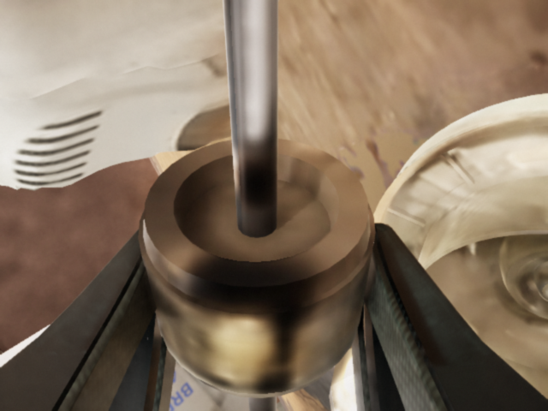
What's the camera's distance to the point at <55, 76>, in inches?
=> Roughly 9.5in from the viewpoint.
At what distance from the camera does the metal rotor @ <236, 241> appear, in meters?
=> Roughly 0.085m.
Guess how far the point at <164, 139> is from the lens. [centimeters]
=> The camera is 30.4cm from the point at <164, 139>.
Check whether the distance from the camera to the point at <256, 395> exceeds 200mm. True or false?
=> False.
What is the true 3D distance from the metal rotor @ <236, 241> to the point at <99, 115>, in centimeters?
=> Looks like 20.5cm.
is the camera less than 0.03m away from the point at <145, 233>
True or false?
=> False.
